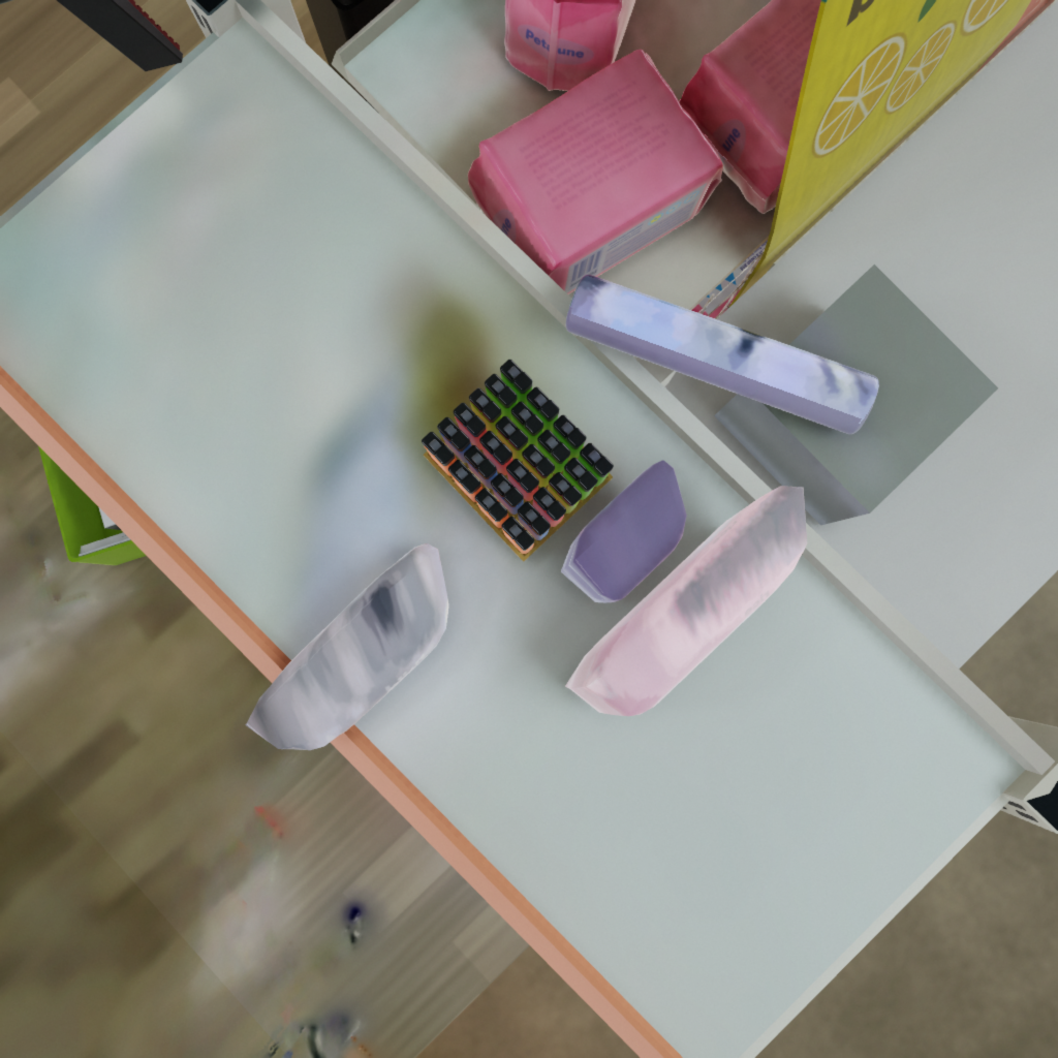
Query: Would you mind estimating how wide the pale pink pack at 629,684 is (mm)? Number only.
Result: 48
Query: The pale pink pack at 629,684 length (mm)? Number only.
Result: 164
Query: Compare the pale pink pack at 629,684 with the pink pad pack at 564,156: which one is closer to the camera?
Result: pale pink pack
